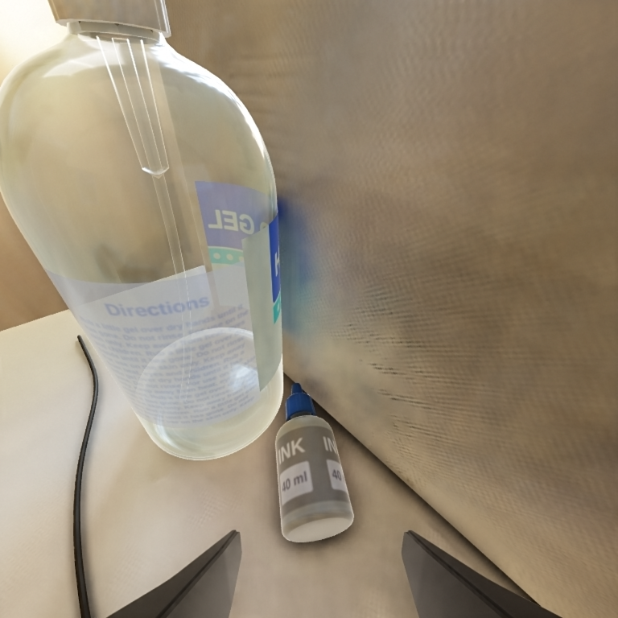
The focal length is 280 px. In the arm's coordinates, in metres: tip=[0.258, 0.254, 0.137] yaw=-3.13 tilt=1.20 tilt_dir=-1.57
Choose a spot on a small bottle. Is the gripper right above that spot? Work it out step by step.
Small bottle: pixel (318, 504)
Going straight down, the gripper lands at: (313, 576)
Offset right in the picture ≈ 0.000 m
Offset up in the picture ≈ 0.019 m
Picture right, in the arm's axes = (cos(yaw), sin(yaw)) = (cos(-3.13), sin(-3.13)) = (-1.000, -0.012)
Picture up, in the arm's axes = (-sin(yaw), cos(yaw)) = (0.012, -1.000)
Move = offset right × picture right + offset up × picture up = 0.000 × (-1.000, -0.012) + 0.019 × (0.012, -1.000) = (0.000, -0.019) m
Target = tip + move = (0.258, 0.254) + (0.000, -0.019) = (0.258, 0.235) m
Distance to move = √(0.000² + (-0.019)²) = 0.019 m
Lined up (within 0.02 m)? 0.019 < 0.02, so yes
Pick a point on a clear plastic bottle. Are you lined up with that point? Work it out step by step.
Clear plastic bottle: pixel (146, 282)
Going straight down, the gripper lands at: (313, 576)
Offset right in the picture ≈ -0.060 m
Offset up in the picture ≈ 0.050 m
Picture right, in the arm's axes = (cos(yaw), sin(yaw)) = (cos(-3.13), sin(-3.13)) = (-1.000, -0.012)
Picture up, in the arm's axes = (-sin(yaw), cos(yaw)) = (0.012, -1.000)
Move = offset right × picture right + offset up × picture up = -0.060 × (-1.000, -0.012) + 0.050 × (0.012, -1.000) = (0.061, -0.049) m
Target = tip + move = (0.258, 0.254) + (0.061, -0.049) = (0.319, 0.205) m
Distance to move = √(0.061² + (-0.049)²) = 0.078 m
Lined up (within 0.02 m)? 0.078 ≥ 0.02, so no
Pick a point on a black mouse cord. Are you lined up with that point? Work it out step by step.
Black mouse cord: pixel (78, 575)
Going straight down, the gripper lands at: (313, 576)
Offset right in the picture ≈ -0.111 m
Offset up in the picture ≈ -0.001 m
Picture right, in the arm's axes = (cos(yaw), sin(yaw)) = (cos(-3.13), sin(-3.13)) = (-1.000, -0.012)
Picture up, in the arm's axes = (-sin(yaw), cos(yaw)) = (0.012, -1.000)
Move = offset right × picture right + offset up × picture up = -0.111 × (-1.000, -0.012) + (-0.001) × (0.012, -1.000) = (0.111, 0.002) m
Target = tip + move = (0.258, 0.254) + (0.111, 0.002) = (0.369, 0.256) m
Distance to move = √(0.111² + 0.002²) = 0.111 m
Lined up (within 0.02 m)? 0.111 ≥ 0.02, so no
